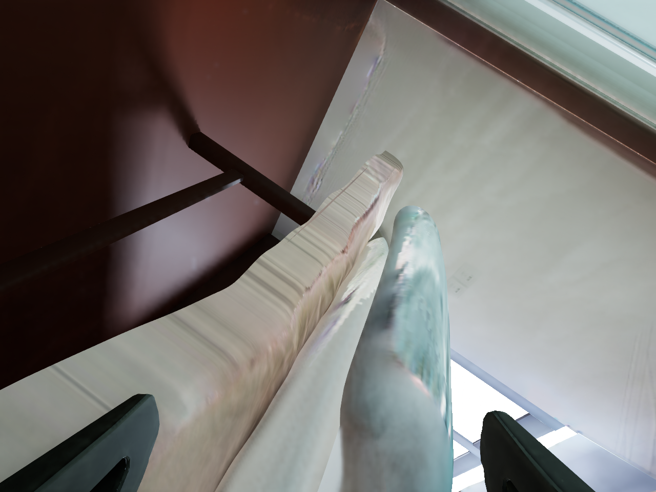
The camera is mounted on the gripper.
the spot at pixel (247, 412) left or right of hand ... Left.
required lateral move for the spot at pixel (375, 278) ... Right.
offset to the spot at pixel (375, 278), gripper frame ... Right: 5.3 centimetres; down: 12.3 centimetres; forward: 28.7 centimetres.
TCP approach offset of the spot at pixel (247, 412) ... 7.9 centimetres.
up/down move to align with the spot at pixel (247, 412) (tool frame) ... Down: 10.1 centimetres.
